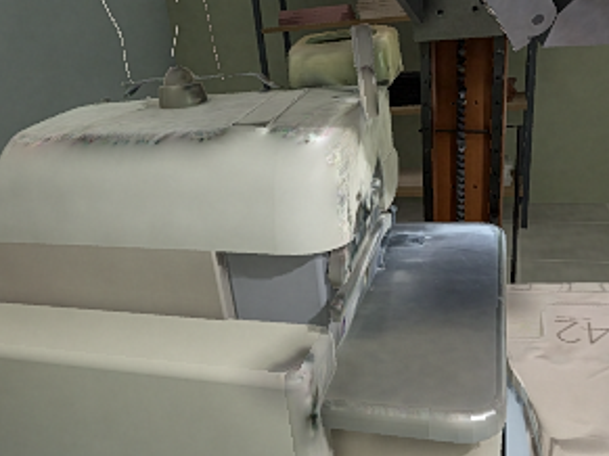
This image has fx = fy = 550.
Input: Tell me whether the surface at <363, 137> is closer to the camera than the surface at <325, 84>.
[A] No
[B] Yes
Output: B
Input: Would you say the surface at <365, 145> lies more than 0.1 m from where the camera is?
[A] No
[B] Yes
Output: B
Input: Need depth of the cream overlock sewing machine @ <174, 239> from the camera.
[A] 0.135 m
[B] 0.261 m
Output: B
